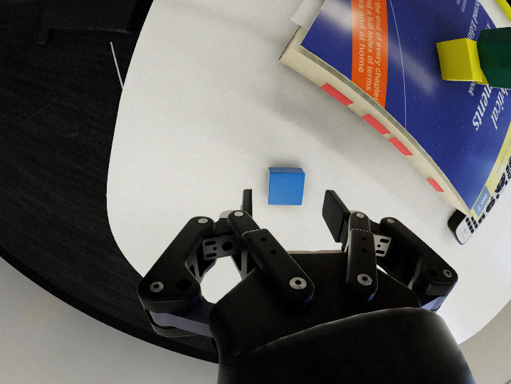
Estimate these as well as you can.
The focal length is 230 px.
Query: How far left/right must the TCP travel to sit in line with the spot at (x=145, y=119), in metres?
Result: Around 0.118 m left.
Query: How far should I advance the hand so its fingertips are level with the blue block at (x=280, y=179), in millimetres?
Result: 19 mm forward.
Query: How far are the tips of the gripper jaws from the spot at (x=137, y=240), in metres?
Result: About 0.169 m straight-line.
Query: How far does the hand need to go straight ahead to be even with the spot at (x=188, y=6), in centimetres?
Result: 3.5 cm or so.
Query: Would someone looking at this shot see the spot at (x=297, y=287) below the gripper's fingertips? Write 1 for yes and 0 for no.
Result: 1.
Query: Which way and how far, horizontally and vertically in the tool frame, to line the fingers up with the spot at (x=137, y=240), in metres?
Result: Move 0.150 m left and 0.071 m down.
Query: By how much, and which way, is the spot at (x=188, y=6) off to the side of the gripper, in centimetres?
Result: I'd say 7.8 cm left.
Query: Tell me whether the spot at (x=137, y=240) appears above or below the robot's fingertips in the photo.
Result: In the photo, the spot at (x=137, y=240) is below the robot's fingertips.
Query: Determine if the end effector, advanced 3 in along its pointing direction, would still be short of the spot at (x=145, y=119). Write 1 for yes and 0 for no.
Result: 0
